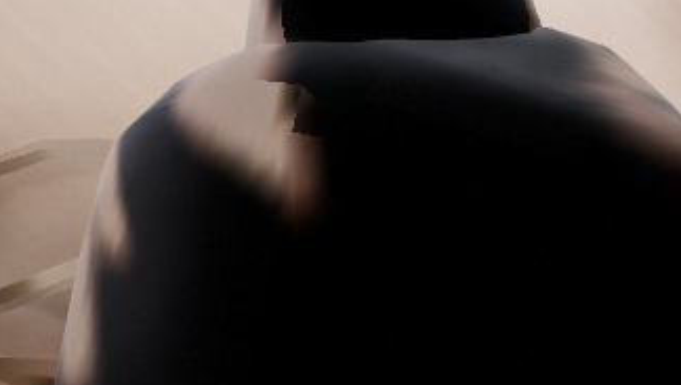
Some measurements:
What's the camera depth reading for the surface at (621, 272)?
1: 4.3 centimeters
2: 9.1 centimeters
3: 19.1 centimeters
2: 9.1 centimeters
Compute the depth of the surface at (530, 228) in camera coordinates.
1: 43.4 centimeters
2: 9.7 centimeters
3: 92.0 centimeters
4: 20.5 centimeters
2: 9.7 centimeters
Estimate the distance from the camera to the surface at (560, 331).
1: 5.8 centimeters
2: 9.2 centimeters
2: 9.2 centimeters
